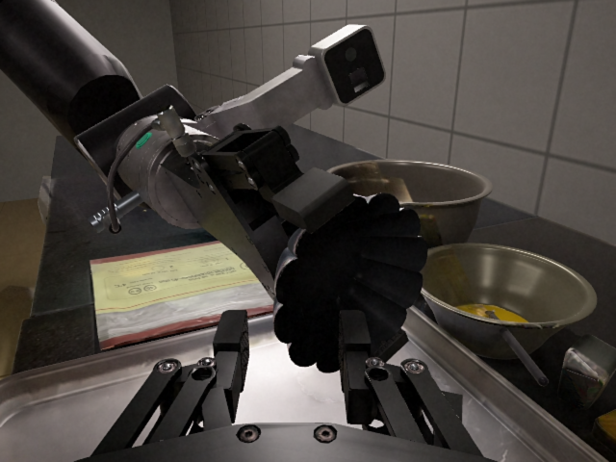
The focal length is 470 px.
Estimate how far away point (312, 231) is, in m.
0.14
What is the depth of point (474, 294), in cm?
54.2
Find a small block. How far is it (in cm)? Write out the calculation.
Location: (579, 369)
Edge pixels: (566, 402), (602, 340)
Size in pixels = sqrt((602 - 566)^2 + (402 - 340)^2) = 72 px
Real size ≈ 6.1 cm
Distance = focal length * real size / size in pixels = 470 * 6.1 / 72 = 39.8 cm
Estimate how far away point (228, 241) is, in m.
0.23
